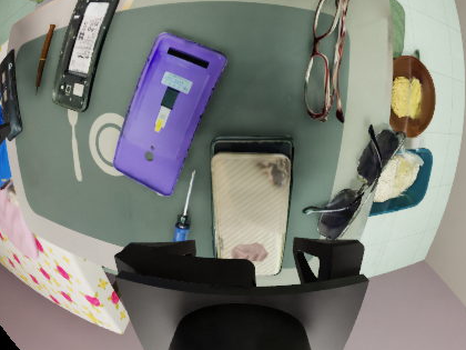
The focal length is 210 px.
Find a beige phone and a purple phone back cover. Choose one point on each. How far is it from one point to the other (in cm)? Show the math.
Beige phone: at (253, 201), depth ≈ 18.4 cm
Purple phone back cover: at (165, 123), depth ≈ 18.6 cm
Offset across the image ≈ 10.9 cm
Depth offset = 18.6 - 18.4 = 0.2 cm
Distance = √(offset across the image² + depth offset²) = √(10.9² + 0.2²) = 10.9 cm
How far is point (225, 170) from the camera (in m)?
0.178
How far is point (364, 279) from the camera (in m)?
0.063
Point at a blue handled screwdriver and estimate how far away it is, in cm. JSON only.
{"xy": [182, 223], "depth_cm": 20.1}
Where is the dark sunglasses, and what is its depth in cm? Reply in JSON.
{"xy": [388, 146], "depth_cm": 18.7}
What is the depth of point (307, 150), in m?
0.194
